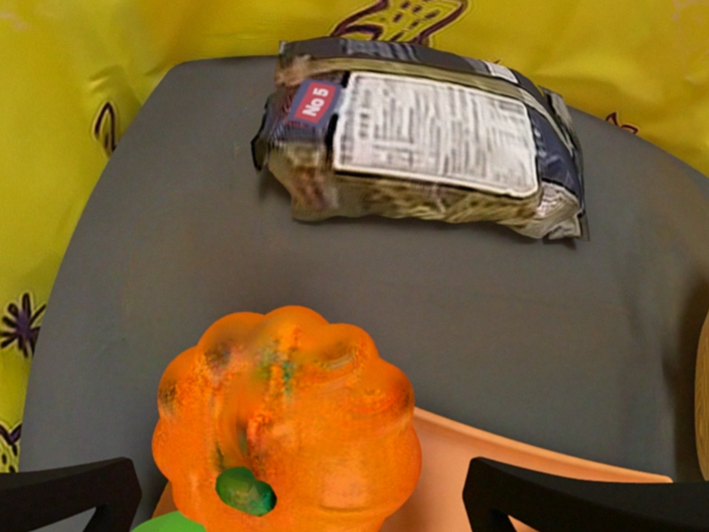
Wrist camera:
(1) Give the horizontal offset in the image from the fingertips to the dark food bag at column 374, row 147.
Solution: Right: 0.030 m.
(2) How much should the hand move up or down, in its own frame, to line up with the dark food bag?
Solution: Up: 0.106 m.
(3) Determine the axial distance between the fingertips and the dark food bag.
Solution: About 0.072 m.
